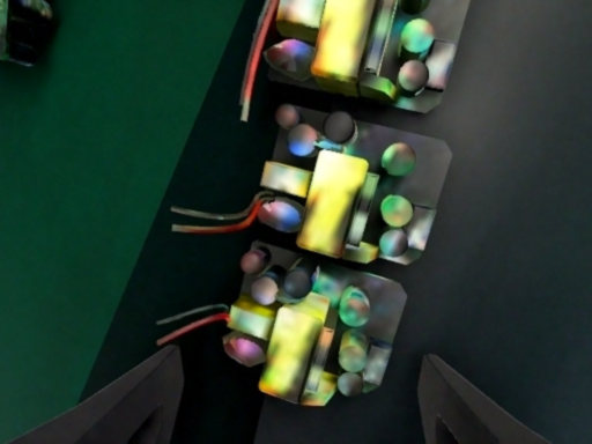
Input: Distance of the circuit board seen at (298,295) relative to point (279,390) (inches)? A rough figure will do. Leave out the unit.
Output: 1
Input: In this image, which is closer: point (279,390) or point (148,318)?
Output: point (279,390)
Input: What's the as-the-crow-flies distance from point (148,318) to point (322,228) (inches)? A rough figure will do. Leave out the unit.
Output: 3
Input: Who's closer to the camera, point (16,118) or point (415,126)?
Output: point (415,126)
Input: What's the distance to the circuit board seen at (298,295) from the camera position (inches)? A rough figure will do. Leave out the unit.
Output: 4
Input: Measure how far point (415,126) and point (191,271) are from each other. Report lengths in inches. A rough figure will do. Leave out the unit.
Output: 3
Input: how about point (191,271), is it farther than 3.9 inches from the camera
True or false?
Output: true
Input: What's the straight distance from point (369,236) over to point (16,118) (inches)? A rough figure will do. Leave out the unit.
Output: 5
